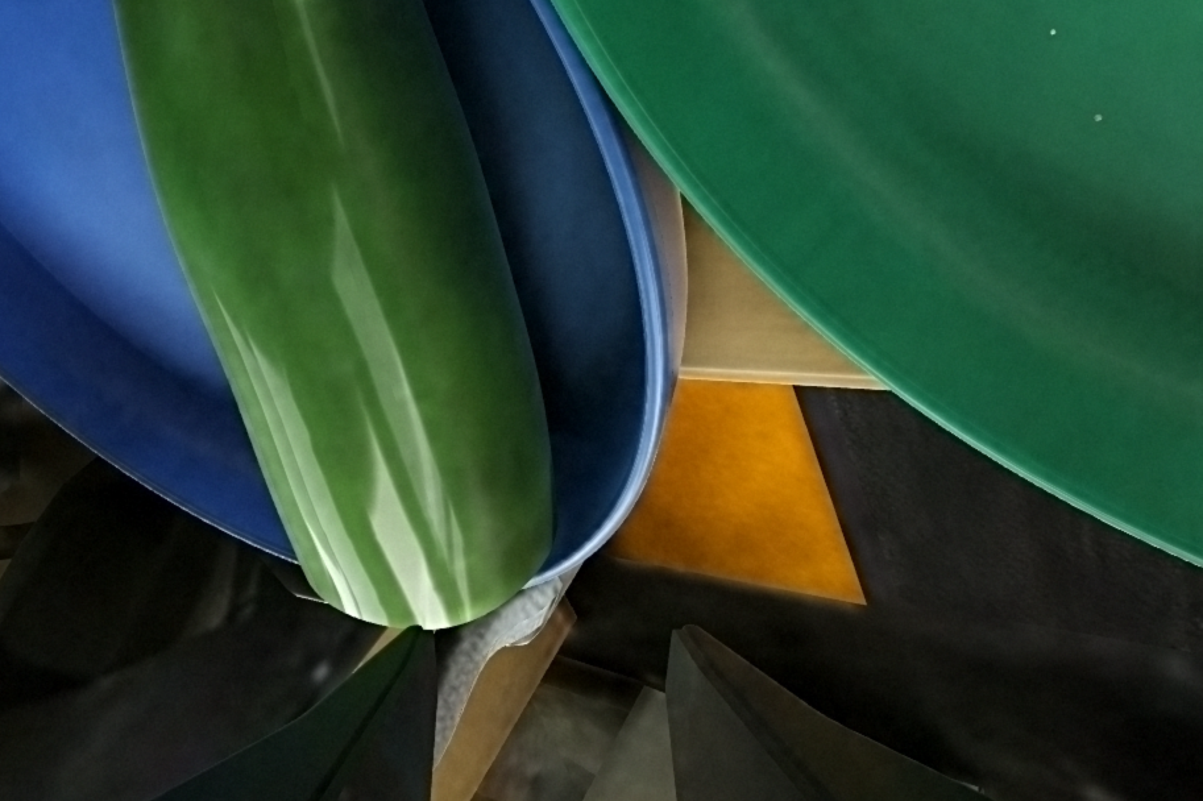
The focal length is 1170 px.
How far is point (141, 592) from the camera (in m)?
0.76
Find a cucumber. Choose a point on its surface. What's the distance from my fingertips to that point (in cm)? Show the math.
Where the fingertips would meet: at (551, 654), depth ≈ 12.8 cm
Cucumber: at (409, 482), depth ≈ 14.7 cm
Ahead = object depth − fingertip depth = 14.7 − 12.8 = 1.9 cm
Right of the fingertips ≈ -1.8 cm
Down from the fingertips ≈ -1.6 cm
Distance = √(ahead² + right² + down²) = √(1.9² + (-1.8)² + (-1.6)²) = 3.1 cm
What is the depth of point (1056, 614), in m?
1.31
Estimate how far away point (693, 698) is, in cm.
10.9
